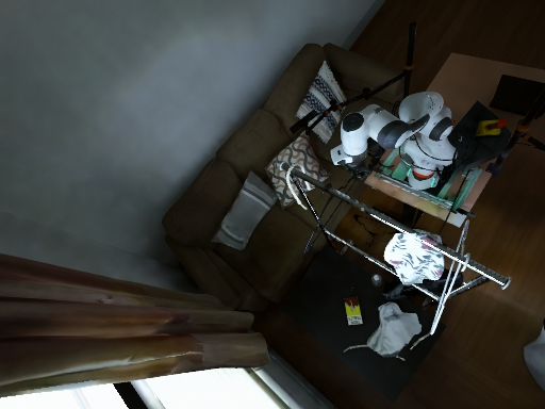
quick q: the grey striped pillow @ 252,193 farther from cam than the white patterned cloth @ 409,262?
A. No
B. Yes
B
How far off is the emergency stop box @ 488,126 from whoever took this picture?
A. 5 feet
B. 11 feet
A
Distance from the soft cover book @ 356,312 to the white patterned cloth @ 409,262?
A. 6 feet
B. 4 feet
B
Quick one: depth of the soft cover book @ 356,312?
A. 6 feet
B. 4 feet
A
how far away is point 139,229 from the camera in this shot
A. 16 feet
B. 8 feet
B
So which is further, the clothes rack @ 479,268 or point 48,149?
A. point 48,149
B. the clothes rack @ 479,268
A
